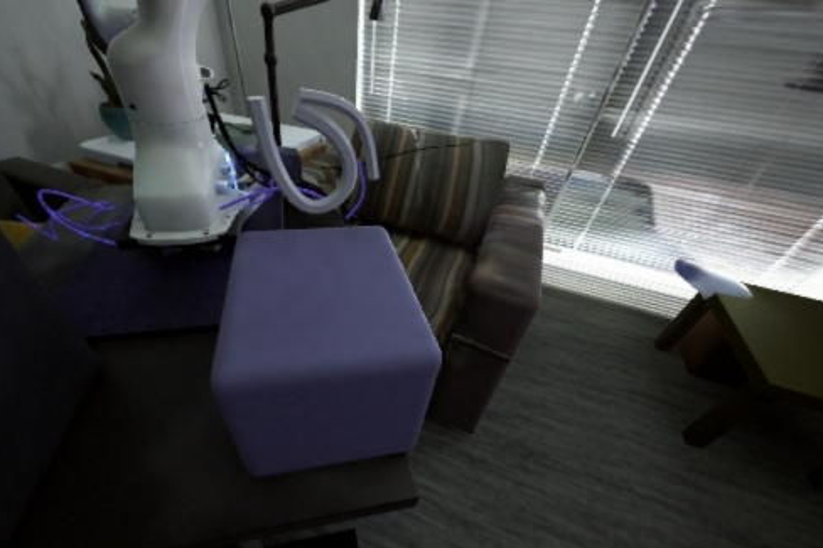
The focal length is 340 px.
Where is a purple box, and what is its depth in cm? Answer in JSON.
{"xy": [280, 392], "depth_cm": 22.7}
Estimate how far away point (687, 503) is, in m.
1.025
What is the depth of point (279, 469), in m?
0.301
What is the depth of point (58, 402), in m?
0.323
